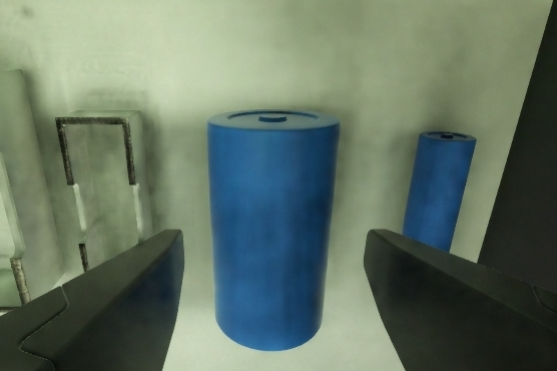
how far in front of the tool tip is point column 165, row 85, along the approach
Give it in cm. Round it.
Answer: I'd say 3 cm.
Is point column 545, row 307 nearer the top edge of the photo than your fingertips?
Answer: No.
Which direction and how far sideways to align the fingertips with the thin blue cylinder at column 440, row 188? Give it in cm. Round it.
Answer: I'd say 5 cm to the right.
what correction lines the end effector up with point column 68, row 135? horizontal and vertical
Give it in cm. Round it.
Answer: Approximately 5 cm to the left and 3 cm up.
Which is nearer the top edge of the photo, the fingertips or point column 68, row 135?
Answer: Point column 68, row 135 is nearer the top of the photo than the fingertips.
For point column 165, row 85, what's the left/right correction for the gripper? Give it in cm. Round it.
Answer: It comes to 3 cm to the left.
